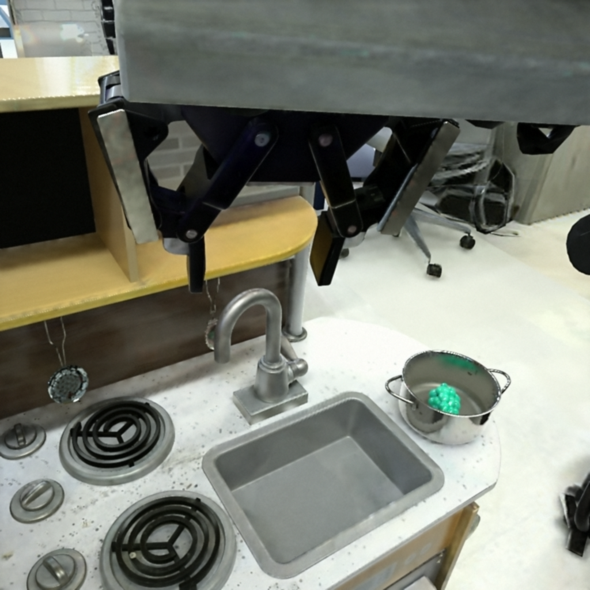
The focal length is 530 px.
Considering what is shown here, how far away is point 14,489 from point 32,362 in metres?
0.15

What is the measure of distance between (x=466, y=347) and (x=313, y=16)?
1834 mm

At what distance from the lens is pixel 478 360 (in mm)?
1757

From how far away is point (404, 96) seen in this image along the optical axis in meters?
0.10

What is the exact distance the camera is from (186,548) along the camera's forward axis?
0.54 metres

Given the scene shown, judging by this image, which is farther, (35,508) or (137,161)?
(35,508)

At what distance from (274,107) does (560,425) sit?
1.68 m

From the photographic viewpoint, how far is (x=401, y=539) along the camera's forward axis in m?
0.57

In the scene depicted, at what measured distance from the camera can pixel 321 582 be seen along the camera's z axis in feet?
1.72

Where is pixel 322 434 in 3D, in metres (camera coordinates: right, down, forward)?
(0.039, 0.195, 0.741)

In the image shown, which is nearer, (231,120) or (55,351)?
(231,120)

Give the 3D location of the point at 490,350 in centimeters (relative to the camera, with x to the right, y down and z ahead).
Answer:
(66.5, 18.8, 180.9)

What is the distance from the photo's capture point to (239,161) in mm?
204

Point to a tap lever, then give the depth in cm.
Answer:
(299, 367), 72.0 cm

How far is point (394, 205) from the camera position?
0.24m

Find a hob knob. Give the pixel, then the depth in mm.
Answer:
[63,563], 511 mm

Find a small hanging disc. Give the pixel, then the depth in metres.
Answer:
[208,337], 0.717 metres

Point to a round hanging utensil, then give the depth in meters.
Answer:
[78, 372], 0.632 meters

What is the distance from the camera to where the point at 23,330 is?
0.63 meters

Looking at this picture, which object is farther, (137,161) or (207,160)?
(207,160)

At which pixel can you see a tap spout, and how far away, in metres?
(226, 316), 0.586 metres

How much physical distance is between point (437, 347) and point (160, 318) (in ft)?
4.18

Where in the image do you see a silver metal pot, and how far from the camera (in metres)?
(475, 380), 0.745 metres
